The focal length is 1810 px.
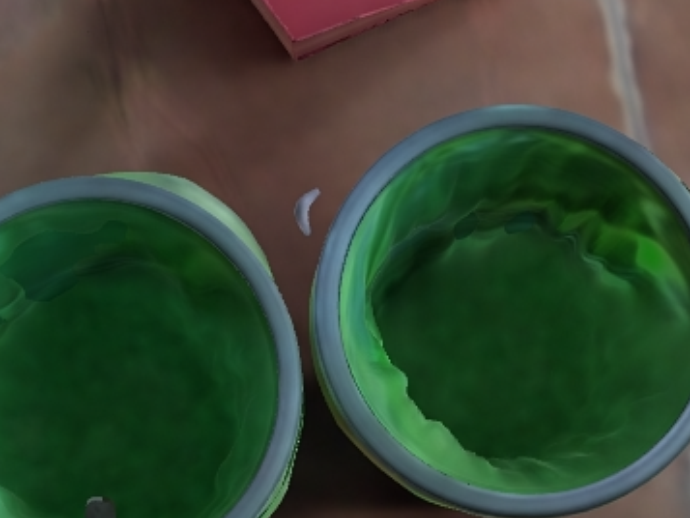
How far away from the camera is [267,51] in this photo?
57.71 inches

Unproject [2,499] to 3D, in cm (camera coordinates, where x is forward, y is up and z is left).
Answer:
(120.8, -16.2, 23.0)

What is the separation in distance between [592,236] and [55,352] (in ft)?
1.40

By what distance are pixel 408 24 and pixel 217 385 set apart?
0.35 metres

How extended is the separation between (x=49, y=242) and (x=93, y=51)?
29.4 centimetres

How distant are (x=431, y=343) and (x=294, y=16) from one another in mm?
292

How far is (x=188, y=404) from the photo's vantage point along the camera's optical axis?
1376 mm

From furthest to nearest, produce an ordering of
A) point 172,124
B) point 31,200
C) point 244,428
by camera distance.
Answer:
1. point 172,124
2. point 244,428
3. point 31,200

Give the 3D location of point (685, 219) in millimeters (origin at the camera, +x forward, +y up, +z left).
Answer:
(1148, 25, -215)

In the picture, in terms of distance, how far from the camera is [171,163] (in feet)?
4.73

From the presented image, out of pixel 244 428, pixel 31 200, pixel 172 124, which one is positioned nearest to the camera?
pixel 31 200

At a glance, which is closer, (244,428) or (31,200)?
(31,200)

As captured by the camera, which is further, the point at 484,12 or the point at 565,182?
the point at 484,12

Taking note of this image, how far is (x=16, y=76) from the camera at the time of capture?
145.1cm

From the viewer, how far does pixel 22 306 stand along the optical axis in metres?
1.30

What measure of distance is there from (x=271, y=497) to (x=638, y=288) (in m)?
0.29

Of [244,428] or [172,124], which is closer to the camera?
[244,428]

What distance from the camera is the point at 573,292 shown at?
4.426 ft

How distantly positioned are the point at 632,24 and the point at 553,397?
324 mm

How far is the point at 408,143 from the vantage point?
1.15 meters

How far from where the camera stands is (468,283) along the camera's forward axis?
55.67 inches

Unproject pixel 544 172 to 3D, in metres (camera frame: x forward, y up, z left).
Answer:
(1.221, 0.058, -0.134)

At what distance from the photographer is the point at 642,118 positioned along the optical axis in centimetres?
146.8
